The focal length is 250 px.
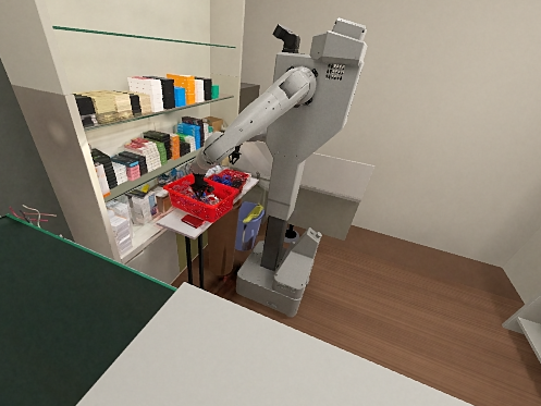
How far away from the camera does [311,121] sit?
129.7cm

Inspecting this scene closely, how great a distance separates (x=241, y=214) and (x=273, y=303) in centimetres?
99.7

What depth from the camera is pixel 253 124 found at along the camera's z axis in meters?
0.998

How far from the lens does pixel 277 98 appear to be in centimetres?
104.3

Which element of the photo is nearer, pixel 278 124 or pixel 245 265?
pixel 278 124

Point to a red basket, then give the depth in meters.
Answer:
[224,200], 1.479 meters

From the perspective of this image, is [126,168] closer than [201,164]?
No

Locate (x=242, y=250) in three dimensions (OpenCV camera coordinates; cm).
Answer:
(-27.7, 47.2, 237.7)

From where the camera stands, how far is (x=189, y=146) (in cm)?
182.8

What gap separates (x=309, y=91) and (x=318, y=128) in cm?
18.1

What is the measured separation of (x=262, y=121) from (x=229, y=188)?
70.0 cm

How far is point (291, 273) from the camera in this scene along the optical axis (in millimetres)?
1677

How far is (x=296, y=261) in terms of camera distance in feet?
5.630

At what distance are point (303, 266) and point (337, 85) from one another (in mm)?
1087

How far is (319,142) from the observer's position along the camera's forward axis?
1.327m

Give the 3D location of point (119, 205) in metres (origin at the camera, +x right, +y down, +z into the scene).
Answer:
(-0.872, 0.011, 1.350)

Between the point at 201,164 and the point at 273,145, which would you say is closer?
the point at 201,164

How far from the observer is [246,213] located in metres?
2.481

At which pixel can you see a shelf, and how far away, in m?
(131, 185), 1.309 m
